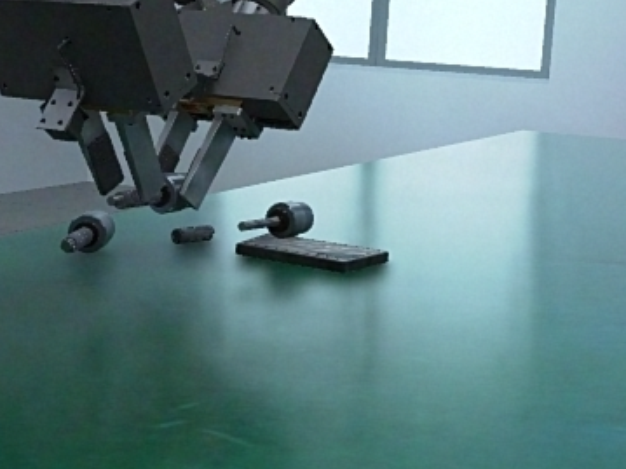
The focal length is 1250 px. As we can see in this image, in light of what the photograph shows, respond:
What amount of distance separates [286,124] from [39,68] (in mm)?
204

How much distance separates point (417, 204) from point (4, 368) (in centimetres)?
89.4

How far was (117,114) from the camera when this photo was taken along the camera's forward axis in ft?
2.97

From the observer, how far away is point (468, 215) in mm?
1438

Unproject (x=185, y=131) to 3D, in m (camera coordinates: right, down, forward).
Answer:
(-0.106, -0.086, 1.056)

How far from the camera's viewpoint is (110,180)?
980mm

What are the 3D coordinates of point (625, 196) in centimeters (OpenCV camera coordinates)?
(44.8, -5.5, 177.5)

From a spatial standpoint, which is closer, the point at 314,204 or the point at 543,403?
the point at 543,403

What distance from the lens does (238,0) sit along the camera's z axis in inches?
42.85

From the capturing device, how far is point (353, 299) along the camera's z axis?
90.8 cm

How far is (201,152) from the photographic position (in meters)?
1.01

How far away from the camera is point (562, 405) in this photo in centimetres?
65.7

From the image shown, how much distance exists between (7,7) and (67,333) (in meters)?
0.27

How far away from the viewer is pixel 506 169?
208.0 centimetres

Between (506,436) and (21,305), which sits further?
(21,305)

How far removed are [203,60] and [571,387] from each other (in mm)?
485

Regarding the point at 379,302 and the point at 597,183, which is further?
the point at 597,183

